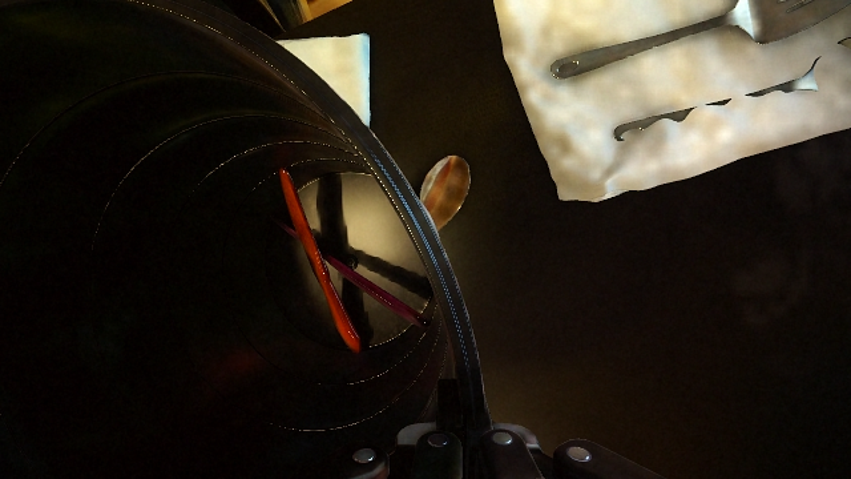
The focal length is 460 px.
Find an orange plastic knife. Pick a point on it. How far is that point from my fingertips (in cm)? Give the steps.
Where the fingertips would meet: pixel (458, 403), depth ≈ 16.5 cm
Orange plastic knife: pixel (294, 205), depth ≈ 37.7 cm
Ahead = object depth - fingertip depth = 37.7 - 16.5 = 21.2 cm
Right of the fingertips ≈ -11.8 cm
Down from the fingertips ≈ -8.6 cm
Distance = √(ahead² + right² + down²) = √(21.2² + (-11.8)² + (-8.6)²) = 25.7 cm
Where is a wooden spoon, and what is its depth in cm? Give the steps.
Pixel: (444, 193)
Edges: (427, 175), (462, 204)
Apparent span = √((462 - 427)² + (204 - 175)²) = 45 px
True span ≈ 4.8 cm
Distance = focal length · true span / apparent span = 460 · 4.8 / 45 = 49.1 cm
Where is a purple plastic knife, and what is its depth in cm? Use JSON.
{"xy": [349, 274], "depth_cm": 38.4}
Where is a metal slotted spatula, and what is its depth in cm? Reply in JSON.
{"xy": [754, 16], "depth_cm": 40.4}
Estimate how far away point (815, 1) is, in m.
0.38
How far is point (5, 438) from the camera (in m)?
0.24
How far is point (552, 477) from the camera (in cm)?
11.3
